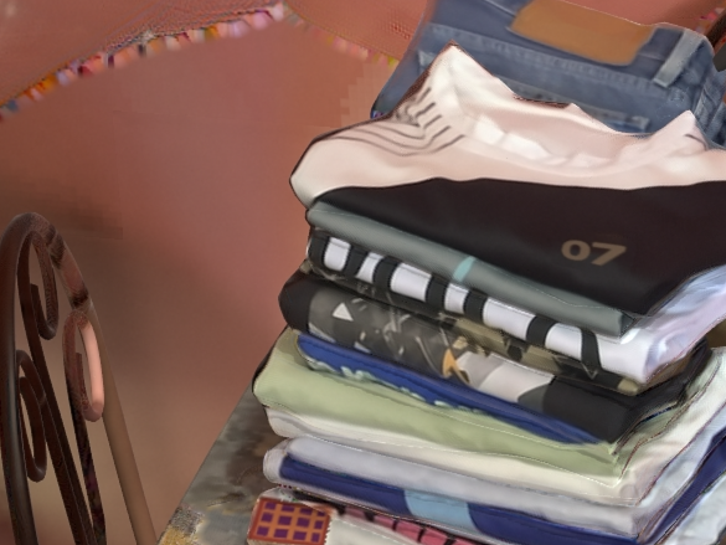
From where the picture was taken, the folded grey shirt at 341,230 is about 3.34m away.
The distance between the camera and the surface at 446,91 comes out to 3.43m.
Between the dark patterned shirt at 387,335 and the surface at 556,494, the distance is 0.15m.
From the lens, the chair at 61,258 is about 3.71m away.
